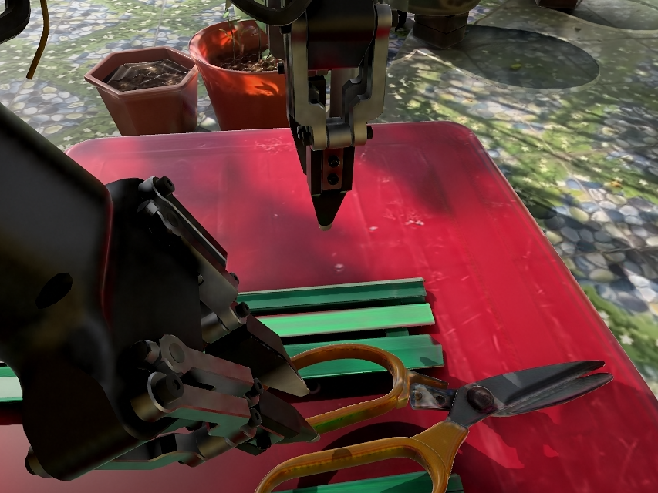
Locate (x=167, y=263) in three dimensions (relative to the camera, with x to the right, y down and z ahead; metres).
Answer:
(-0.051, 0.005, 0.155)

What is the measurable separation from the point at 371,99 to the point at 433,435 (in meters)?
0.16

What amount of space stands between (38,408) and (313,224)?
0.32 metres

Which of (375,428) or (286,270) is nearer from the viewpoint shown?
(375,428)

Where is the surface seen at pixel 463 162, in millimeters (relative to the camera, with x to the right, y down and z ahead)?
(135, -83, 486)

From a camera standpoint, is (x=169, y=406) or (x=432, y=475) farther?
(x=432, y=475)

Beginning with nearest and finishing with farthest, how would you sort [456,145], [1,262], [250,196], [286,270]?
[1,262]
[286,270]
[250,196]
[456,145]

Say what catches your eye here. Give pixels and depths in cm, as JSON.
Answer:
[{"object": "scissors", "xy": [479, 397], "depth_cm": 25.7}, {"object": "light green strip", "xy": [379, 316], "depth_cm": 34.1}]

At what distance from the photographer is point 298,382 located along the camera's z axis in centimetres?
22.1

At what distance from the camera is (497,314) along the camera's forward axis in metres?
0.35

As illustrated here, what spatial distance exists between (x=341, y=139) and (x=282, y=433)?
4.56 inches

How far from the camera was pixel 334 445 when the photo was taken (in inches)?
11.08

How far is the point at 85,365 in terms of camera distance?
0.356 ft

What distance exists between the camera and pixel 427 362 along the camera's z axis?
31.6cm

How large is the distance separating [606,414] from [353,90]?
251 mm

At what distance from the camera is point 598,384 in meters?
0.27

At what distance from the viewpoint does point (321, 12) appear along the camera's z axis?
0.17m

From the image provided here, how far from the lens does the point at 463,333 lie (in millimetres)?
339
